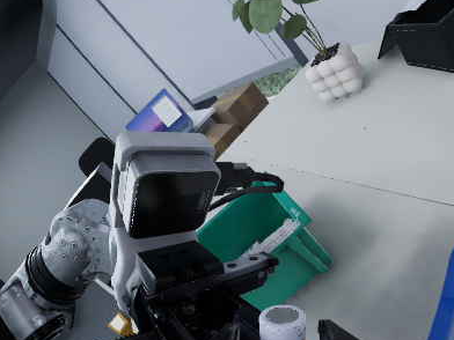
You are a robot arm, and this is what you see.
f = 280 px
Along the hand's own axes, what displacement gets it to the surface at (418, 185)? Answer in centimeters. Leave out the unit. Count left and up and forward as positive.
-16.3, -2.3, 18.5
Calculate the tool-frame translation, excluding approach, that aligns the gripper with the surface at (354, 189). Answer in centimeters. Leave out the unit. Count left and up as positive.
-11.1, -4.7
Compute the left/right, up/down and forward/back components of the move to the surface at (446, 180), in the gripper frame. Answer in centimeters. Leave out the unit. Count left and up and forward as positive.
-18.5, -1.2, 16.5
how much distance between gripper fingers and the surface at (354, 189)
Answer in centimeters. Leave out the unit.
27.3
